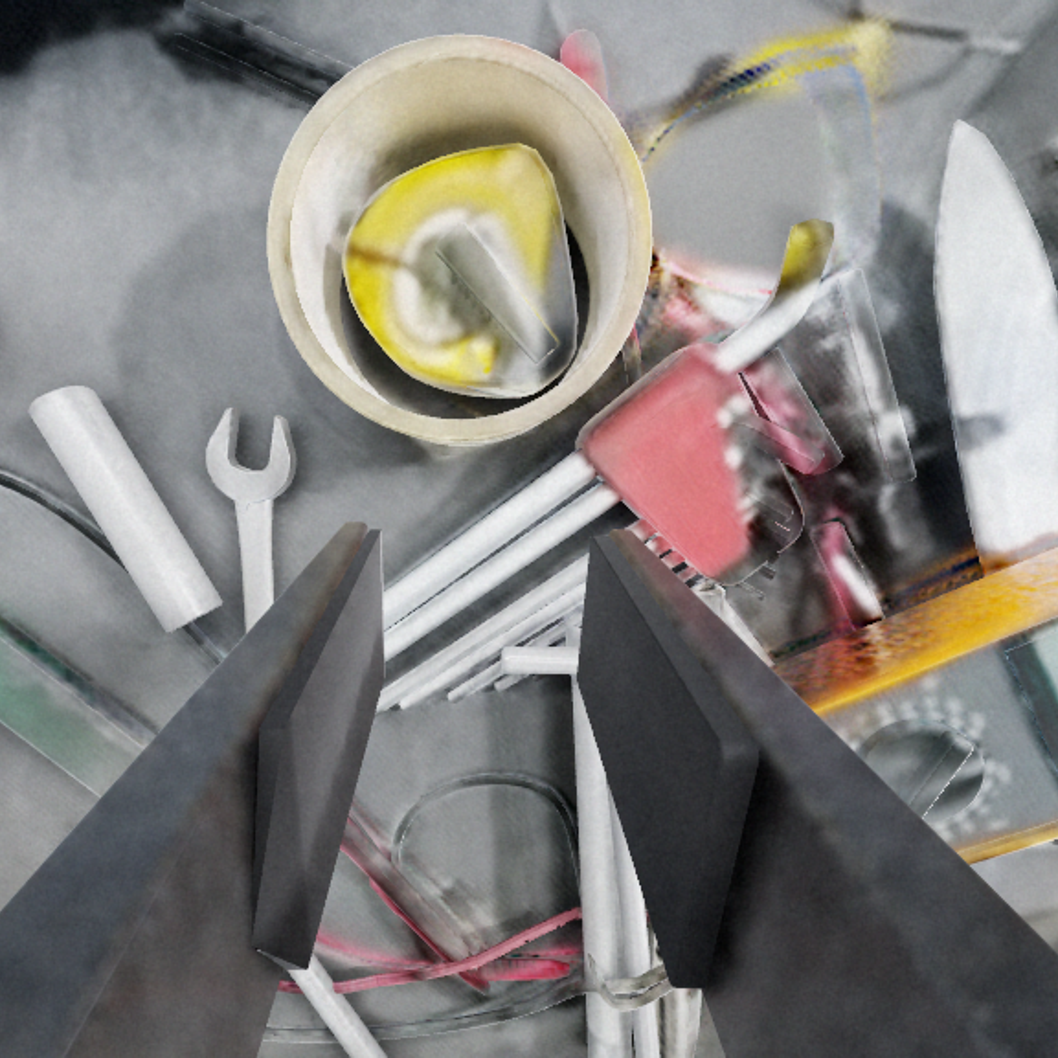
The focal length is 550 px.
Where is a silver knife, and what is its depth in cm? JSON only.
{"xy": [1000, 447], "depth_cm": 16.4}
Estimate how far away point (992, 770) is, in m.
0.16
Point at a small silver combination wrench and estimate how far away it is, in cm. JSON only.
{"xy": [254, 540], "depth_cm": 18.2}
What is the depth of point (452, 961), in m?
0.20
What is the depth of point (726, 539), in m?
0.17
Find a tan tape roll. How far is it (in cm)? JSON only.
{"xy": [483, 98], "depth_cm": 13.7}
